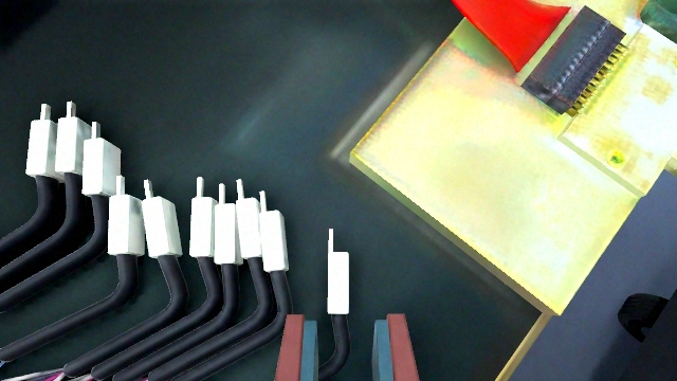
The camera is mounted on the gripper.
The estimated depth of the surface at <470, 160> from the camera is 5.5 in.
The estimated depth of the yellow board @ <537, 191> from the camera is 5.4 in.
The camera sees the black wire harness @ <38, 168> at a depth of 5.4 in.
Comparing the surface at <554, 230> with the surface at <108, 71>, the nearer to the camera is the surface at <554, 230>.
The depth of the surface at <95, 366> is 5.1 in.
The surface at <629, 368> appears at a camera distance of 25.2 in.
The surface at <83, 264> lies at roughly 5.4 in from the camera.
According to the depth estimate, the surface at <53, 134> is 5.6 in from the camera.
